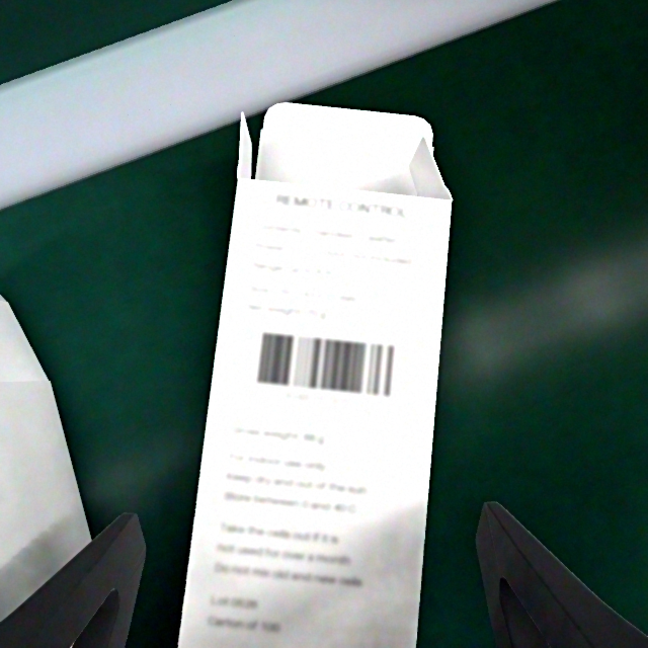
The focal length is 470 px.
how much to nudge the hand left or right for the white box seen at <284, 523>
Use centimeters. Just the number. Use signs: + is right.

-0.7

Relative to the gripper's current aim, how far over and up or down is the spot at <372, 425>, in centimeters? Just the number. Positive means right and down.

1.6, -1.0

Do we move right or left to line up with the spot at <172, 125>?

left

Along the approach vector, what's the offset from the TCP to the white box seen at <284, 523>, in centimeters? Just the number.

0.8

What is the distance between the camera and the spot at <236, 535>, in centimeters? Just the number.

12.2

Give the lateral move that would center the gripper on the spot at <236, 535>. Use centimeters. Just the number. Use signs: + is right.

-1.9

